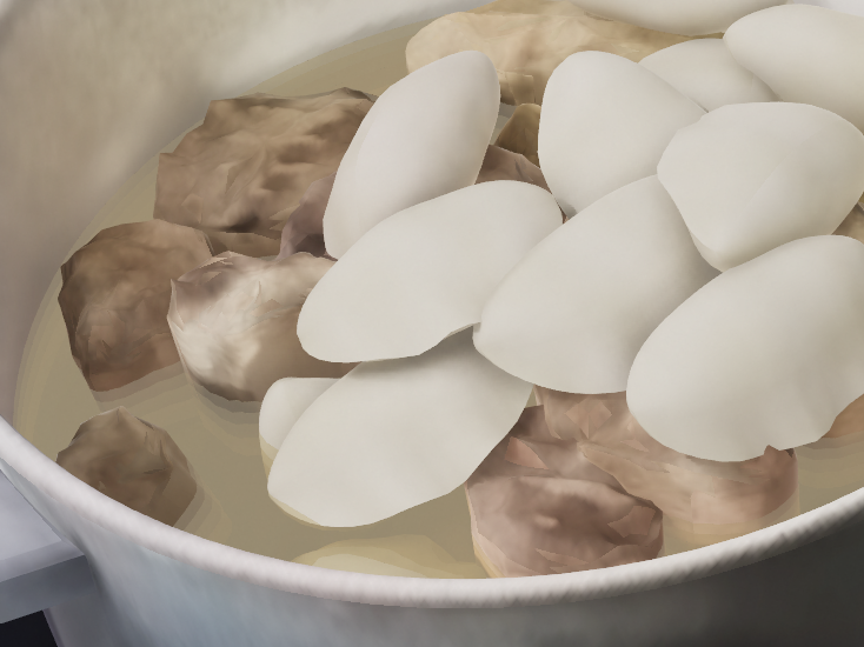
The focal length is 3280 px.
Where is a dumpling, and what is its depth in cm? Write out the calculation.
Location: (713, 374)
Opposite edges: (722, 272), (801, 445)
Span in pixels = √((801 − 722)² + (445 − 272)²) = 190 px
Real span ≈ 2.8 cm
Depth = focal length × real span / span in pixels = 3280 × 2.8 / 190 = 48.3 cm
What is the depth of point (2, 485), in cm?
46.0
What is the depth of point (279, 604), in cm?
43.1
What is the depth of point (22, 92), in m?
0.53
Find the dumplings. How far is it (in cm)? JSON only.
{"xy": [750, 185], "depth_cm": 49.9}
